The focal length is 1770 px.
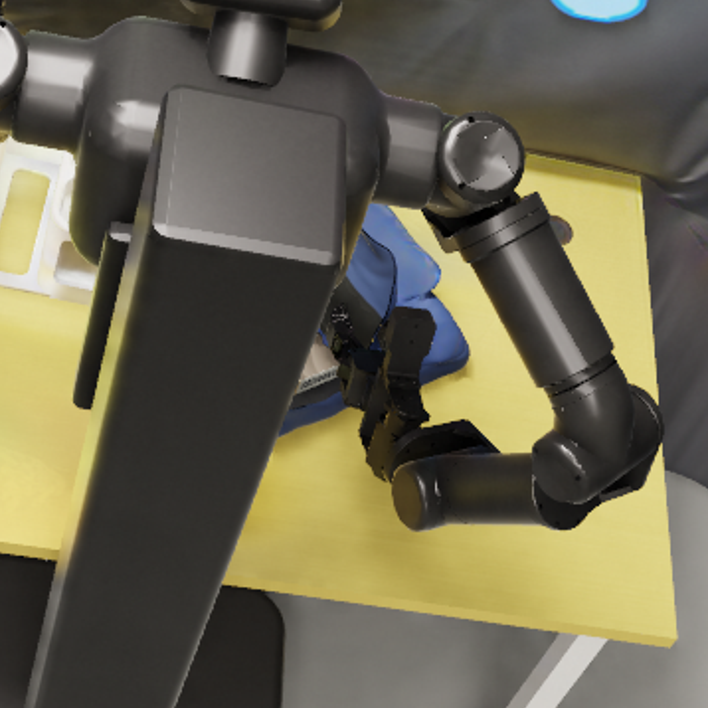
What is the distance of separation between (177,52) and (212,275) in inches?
11.99

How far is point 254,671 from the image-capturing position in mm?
2561

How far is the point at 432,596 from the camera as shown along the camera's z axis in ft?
7.051

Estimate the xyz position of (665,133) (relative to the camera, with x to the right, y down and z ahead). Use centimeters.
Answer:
(44.9, -31.8, 253.6)

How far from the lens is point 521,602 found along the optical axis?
7.133 feet

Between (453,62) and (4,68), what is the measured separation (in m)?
0.979

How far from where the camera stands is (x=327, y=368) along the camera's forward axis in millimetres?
2265

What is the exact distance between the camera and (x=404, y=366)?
1.990m

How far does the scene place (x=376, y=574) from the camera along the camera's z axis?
7.049 ft

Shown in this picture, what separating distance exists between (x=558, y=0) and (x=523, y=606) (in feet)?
2.550

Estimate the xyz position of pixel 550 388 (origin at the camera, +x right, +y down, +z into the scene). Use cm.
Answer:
(18.5, 3.3, 166.2)

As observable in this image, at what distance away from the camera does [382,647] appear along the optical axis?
9.644ft

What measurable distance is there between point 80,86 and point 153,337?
0.273 meters

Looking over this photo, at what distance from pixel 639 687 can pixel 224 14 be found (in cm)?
179.3

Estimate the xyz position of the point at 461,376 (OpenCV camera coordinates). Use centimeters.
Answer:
(14.4, 3.0, 235.8)

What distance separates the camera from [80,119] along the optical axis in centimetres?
155.3

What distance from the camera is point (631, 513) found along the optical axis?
229.4cm
